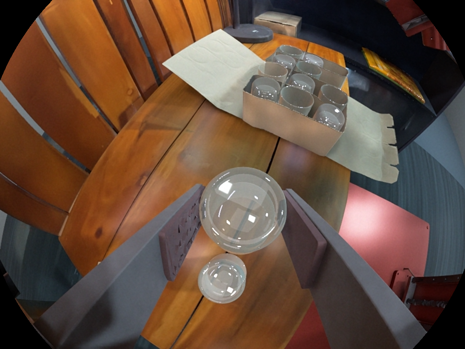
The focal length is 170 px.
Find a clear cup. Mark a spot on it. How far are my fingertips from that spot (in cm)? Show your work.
Where the fingertips would meet: at (243, 204), depth ≈ 9.6 cm
Clear cup: at (232, 196), depth ≈ 8.0 cm
Ahead = object depth − fingertip depth = 8.0 − 9.6 = -1.6 cm
Right of the fingertips ≈ -0.6 cm
Down from the fingertips ≈ -0.6 cm
Total distance = √(ahead² + right² + down²) = √((-1.6)² + (-0.6)² + (-0.6)²) = 1.8 cm
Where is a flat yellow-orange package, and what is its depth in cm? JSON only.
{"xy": [378, 65], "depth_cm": 40.3}
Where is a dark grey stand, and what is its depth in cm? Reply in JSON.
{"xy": [252, 30], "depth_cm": 42.6}
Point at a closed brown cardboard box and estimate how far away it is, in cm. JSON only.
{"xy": [293, 26], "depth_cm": 42.2}
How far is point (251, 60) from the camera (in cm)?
33.8
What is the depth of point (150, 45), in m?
0.264
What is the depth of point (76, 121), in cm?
19.3
